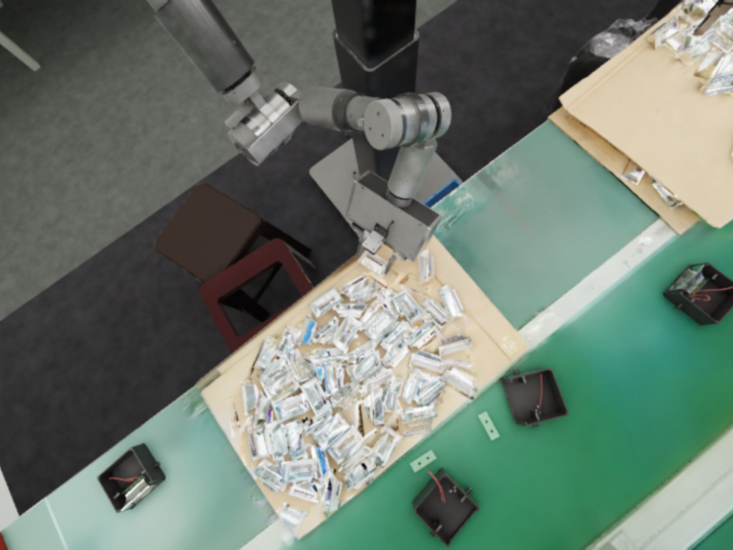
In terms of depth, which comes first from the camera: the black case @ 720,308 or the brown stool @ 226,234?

The black case.

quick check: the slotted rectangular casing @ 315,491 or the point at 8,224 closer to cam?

The slotted rectangular casing @ 315,491.

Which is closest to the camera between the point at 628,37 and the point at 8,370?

The point at 628,37.

